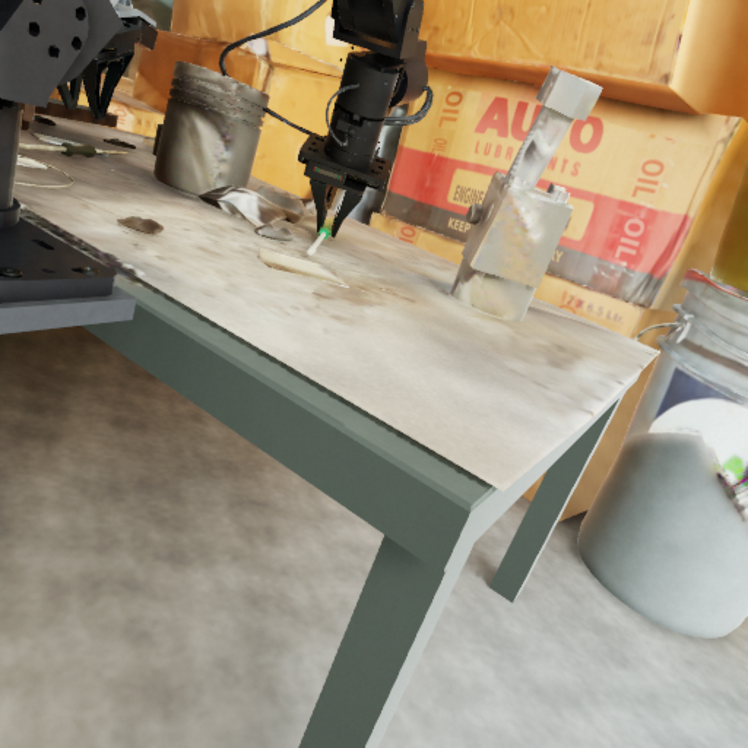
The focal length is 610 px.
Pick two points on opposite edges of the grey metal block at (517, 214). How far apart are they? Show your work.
Real size ≈ 23.8 cm
Edges: (476, 309), (579, 77)
Size in the image = sqrt((579 - 476)^2 + (309 - 77)^2) = 254 px
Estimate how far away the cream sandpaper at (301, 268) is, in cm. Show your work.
Real size ≈ 8.2 cm
Edges: (257, 256), (343, 280)
Size in the image = sqrt((343 - 257)^2 + (280 - 256)^2) = 89 px
Distance = focal length * real size / size in the image = 610 * 8.2 / 89 = 56.2 cm
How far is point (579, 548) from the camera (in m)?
1.087
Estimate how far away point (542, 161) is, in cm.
60.2
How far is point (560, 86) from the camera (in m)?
0.562
